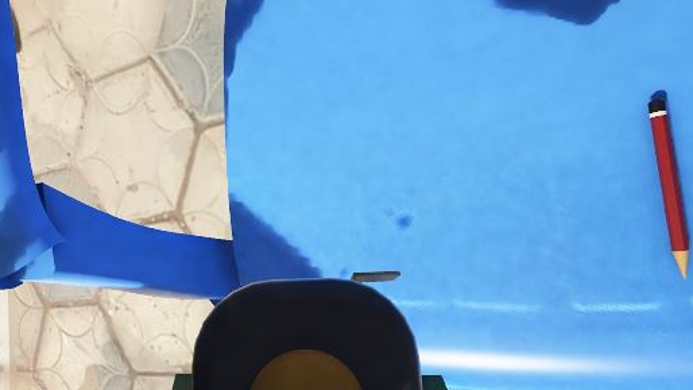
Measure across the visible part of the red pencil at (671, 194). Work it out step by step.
Actual size ≈ 9.1 cm
Endpoints: (655, 98), (685, 277)
Size in the image = √((685 − 655)² + (277 − 98)²) = 181 px
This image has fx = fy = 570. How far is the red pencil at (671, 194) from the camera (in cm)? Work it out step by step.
Distance = focal length × actual size / size in the image = 570 × 9.1 / 181 = 28.7 cm
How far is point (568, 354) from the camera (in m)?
0.319
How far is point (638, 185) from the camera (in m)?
0.300
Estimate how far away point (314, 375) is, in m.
0.142
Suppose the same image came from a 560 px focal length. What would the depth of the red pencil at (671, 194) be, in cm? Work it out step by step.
Distance = focal length × actual size / size in the image = 560 × 9.1 / 181 = 28.2 cm
